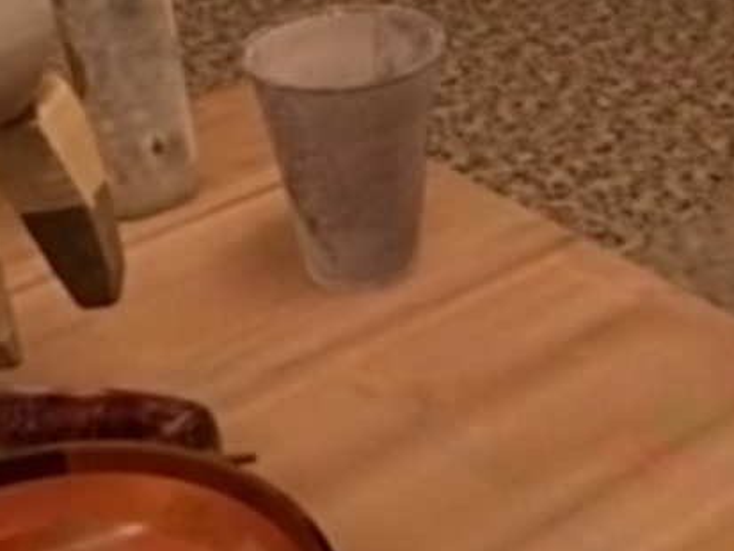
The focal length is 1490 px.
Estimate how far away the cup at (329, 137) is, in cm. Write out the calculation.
True size ≈ 13.7 cm
Endpoints: (312, 277), (347, 5)
Apparent size = √((347 − 312)² + (277 − 5)²) = 274 px
Depth = focal length × true size ÷ apparent size = 1490 × 13.7 ÷ 274 = 74.5 cm
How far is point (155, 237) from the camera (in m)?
0.813
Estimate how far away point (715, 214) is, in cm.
167.2
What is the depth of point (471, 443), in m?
0.636
